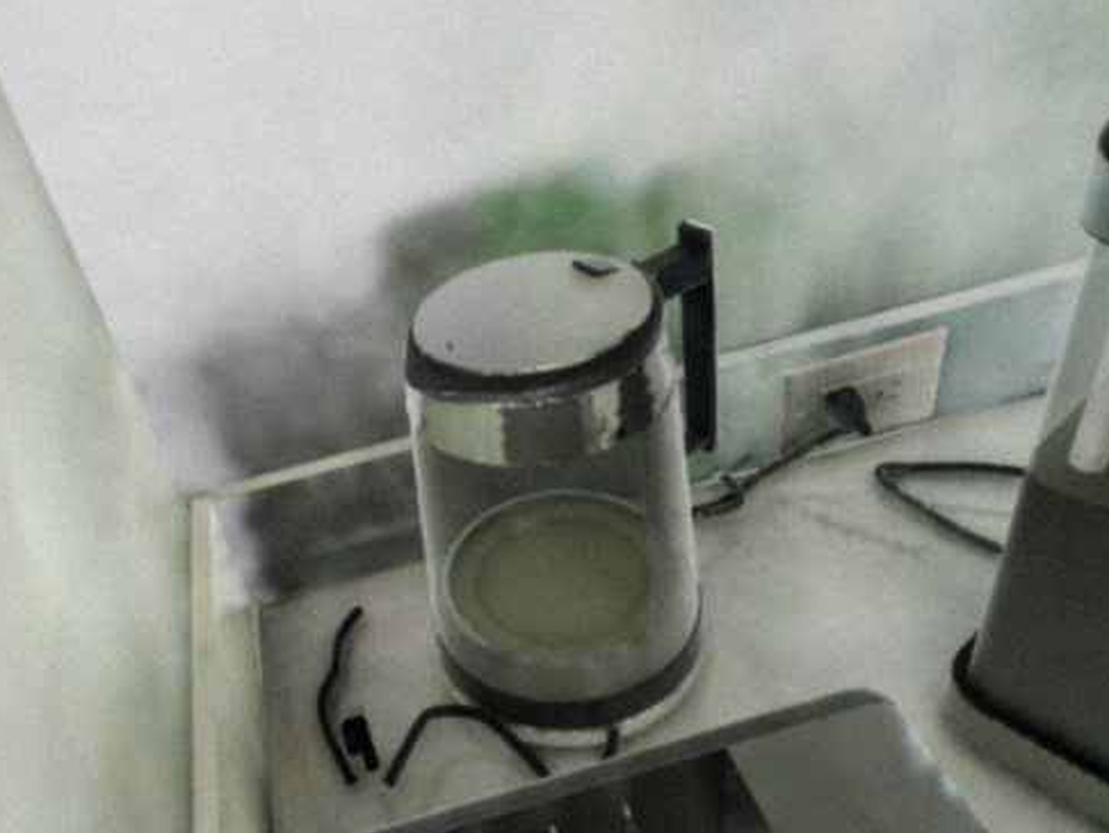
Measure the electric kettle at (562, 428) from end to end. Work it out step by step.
Real size ≈ 26.7 cm
Edges: (558, 251), (571, 729)
Size in the image = √((571 - 558)² + (729 - 251)²) = 478 px
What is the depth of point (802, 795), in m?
0.325
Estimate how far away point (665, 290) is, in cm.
52.1
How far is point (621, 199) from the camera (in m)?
0.592
